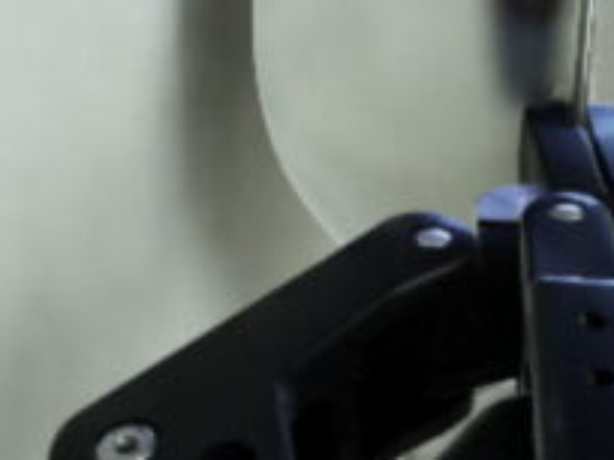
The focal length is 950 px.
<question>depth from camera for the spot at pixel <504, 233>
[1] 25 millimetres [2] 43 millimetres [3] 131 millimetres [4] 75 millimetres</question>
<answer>3</answer>
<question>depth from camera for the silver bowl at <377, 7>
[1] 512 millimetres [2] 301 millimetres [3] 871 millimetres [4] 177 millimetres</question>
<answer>4</answer>
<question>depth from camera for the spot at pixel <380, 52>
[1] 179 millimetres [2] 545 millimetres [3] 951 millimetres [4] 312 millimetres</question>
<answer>1</answer>
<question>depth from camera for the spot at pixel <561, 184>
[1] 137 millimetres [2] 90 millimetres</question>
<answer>1</answer>
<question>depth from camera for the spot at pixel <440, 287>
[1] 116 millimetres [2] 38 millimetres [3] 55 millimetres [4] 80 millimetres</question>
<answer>1</answer>
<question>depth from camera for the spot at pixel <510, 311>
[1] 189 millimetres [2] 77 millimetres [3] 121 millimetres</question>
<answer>3</answer>
